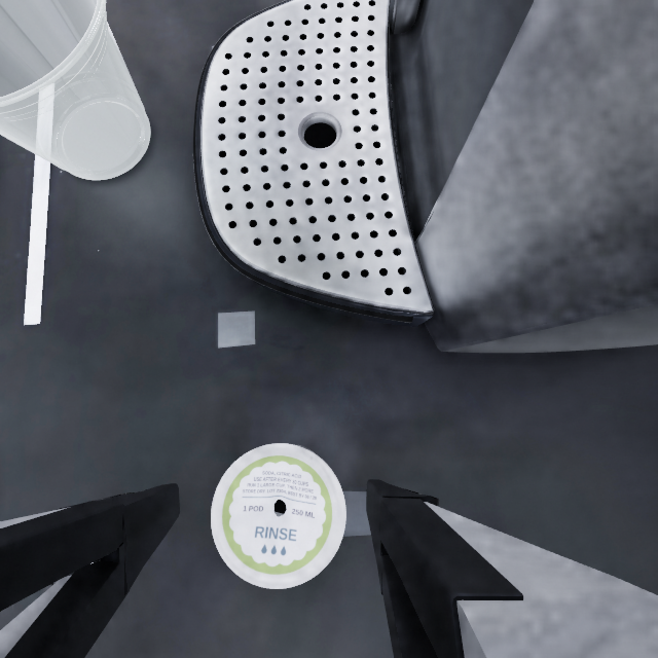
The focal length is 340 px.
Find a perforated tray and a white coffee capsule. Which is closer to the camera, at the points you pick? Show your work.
Perforated tray: pixel (309, 280), depth ≈ 15.1 cm
White coffee capsule: pixel (265, 547), depth ≈ 12.5 cm
Comparison: 12.5 < 15.1
Closer to the camera: white coffee capsule
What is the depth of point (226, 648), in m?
0.156
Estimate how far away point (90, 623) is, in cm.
7.4
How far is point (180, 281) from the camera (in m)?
0.185
